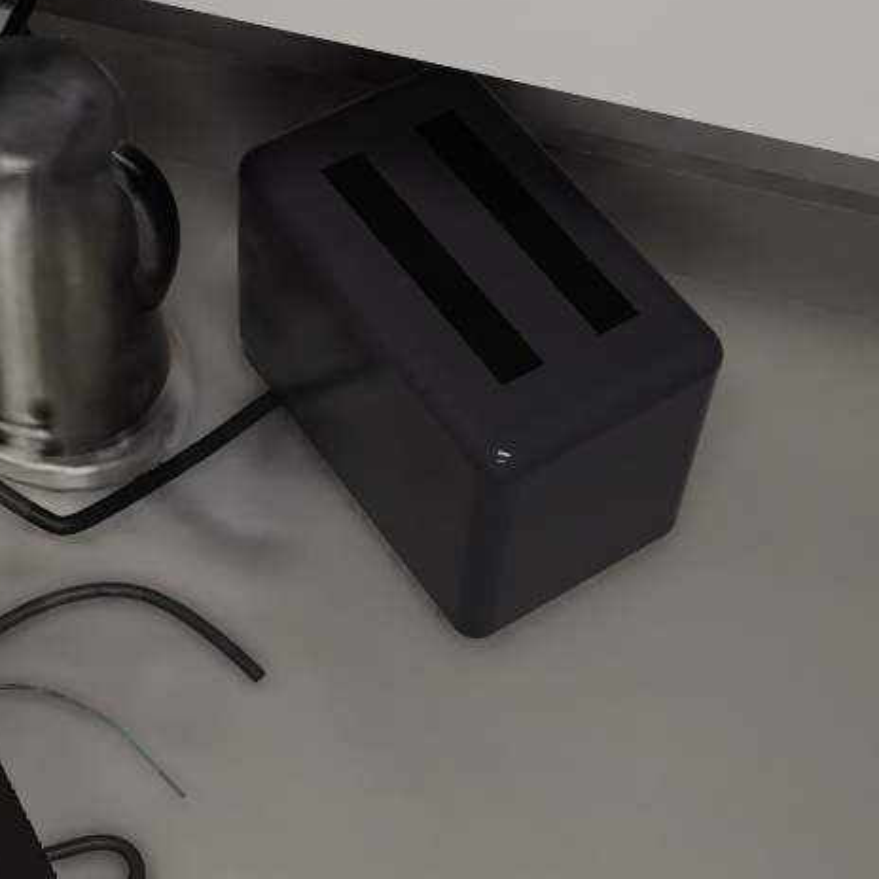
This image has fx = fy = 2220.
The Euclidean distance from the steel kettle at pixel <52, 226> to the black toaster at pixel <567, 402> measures 294 millimetres.
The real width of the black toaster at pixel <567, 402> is 320 millimetres.
